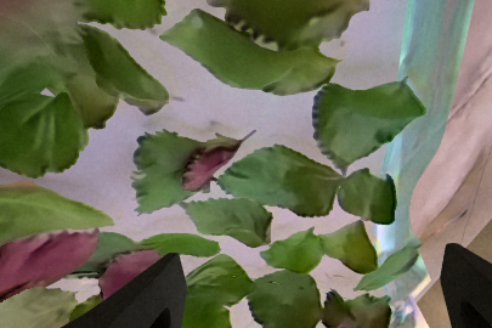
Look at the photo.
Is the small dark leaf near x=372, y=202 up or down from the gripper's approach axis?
down
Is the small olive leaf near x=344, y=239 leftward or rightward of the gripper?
right
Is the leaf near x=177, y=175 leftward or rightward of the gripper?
left
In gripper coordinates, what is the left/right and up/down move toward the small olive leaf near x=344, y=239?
3.6 cm to the right / 13.6 cm down
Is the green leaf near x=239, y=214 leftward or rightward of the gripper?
left
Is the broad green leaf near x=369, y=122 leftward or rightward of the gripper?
right
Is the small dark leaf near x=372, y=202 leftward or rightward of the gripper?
right
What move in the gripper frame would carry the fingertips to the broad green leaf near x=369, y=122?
3.7 cm to the right / 1.1 cm down / 12.6 cm forward
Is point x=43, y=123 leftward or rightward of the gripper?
left
